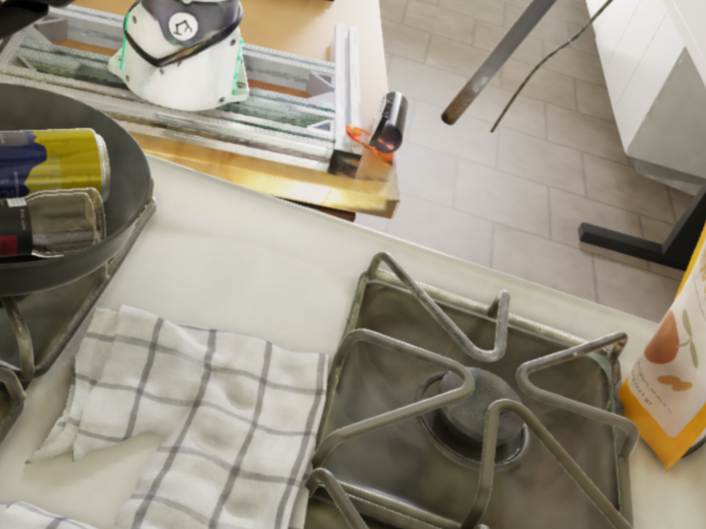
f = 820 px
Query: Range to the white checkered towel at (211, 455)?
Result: 19.3 inches
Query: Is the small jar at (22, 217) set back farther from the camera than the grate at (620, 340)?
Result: no
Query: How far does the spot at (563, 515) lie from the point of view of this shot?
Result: 22.1 inches
